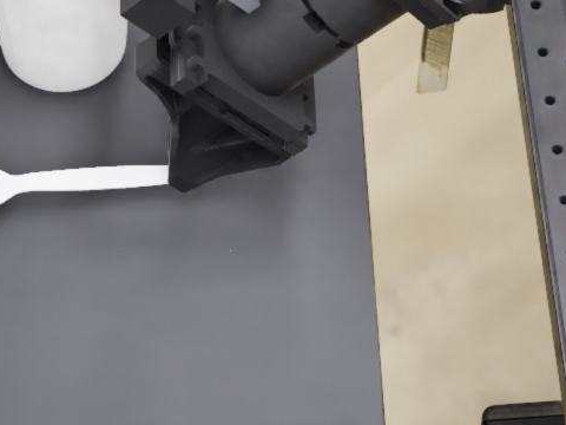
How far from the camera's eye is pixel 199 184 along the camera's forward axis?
4.923 ft

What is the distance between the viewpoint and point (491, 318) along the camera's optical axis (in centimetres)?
236.0

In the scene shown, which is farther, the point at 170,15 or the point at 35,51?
the point at 35,51

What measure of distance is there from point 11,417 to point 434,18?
0.312 m

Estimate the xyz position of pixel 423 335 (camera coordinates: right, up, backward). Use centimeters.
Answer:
(11.6, -10.1, -235.1)

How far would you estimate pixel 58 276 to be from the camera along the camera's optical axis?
59.35 inches

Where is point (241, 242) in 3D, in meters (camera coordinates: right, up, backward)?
(-0.022, -0.016, -1.518)

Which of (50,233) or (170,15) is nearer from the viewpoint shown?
(170,15)

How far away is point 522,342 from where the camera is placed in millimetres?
2347

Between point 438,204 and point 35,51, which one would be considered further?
point 438,204

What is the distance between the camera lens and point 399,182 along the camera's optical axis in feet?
7.976

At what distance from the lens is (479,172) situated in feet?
7.991

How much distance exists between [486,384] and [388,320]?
0.099 metres

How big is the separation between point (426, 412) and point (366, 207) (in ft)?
2.635

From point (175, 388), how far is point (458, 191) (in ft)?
3.221

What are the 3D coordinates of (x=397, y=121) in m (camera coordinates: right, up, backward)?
(0.099, 0.079, -2.465)

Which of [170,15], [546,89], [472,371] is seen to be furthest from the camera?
[472,371]

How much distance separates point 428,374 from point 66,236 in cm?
85.2

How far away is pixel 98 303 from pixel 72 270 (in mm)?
25

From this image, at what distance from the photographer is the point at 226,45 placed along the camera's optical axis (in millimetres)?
1406

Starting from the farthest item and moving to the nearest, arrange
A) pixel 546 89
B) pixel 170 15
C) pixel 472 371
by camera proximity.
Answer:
pixel 472 371, pixel 546 89, pixel 170 15

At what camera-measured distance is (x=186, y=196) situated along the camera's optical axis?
153.4cm

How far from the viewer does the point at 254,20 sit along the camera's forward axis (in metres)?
1.396
